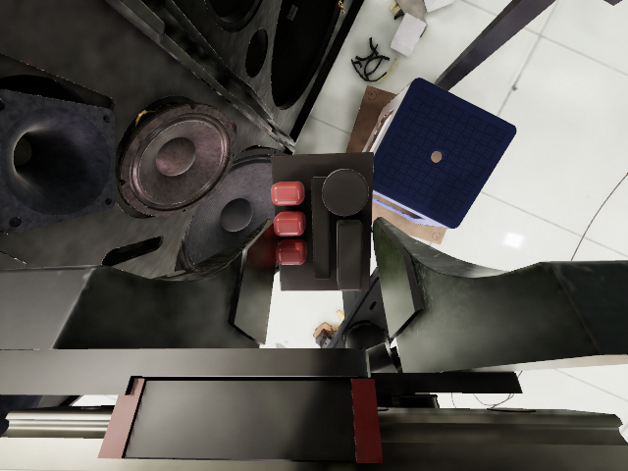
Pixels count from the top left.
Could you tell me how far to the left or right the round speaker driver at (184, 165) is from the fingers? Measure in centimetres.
left 18.2
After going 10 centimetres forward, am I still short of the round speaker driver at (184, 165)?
yes
